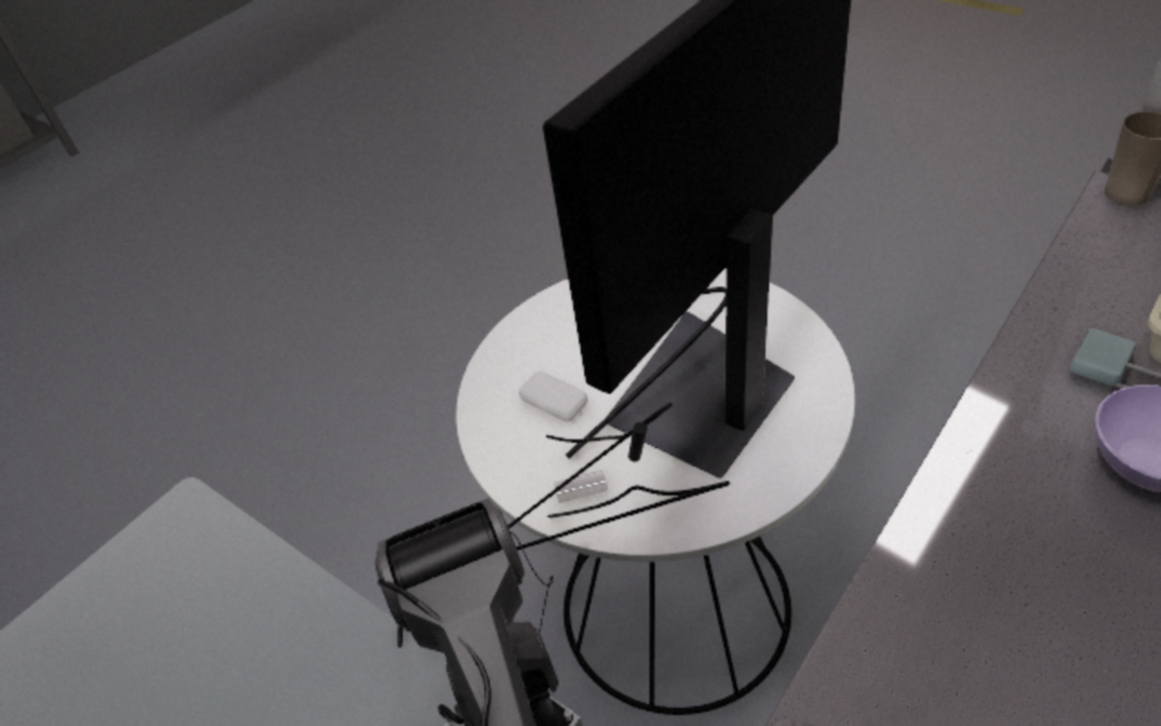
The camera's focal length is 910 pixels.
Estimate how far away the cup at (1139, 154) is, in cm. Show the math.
True span ≈ 13.1 cm
Edge pixels: (1126, 204), (1151, 111)
Apparent span = √((1151 - 1126)² + (204 - 111)²) = 96 px
Distance from the camera = focal length × true span / apparent span = 910 × 13.1 / 96 = 124.2 cm
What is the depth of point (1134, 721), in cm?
82.1
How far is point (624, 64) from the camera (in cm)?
81.0
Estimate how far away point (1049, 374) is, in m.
1.115
